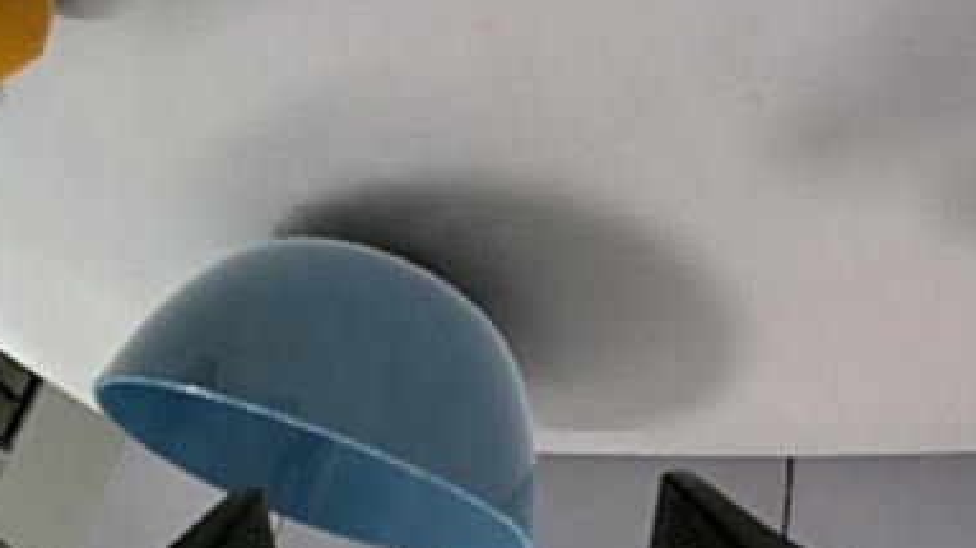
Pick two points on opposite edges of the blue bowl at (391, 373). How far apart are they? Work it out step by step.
Real span ≈ 14.8 cm
Edge pixels: (143, 322), (534, 453)
Span in the image = √((534 − 143)² + (453 − 322)²) = 412 px
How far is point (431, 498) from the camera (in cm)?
33.8
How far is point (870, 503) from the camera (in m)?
0.286
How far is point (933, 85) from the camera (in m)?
0.118
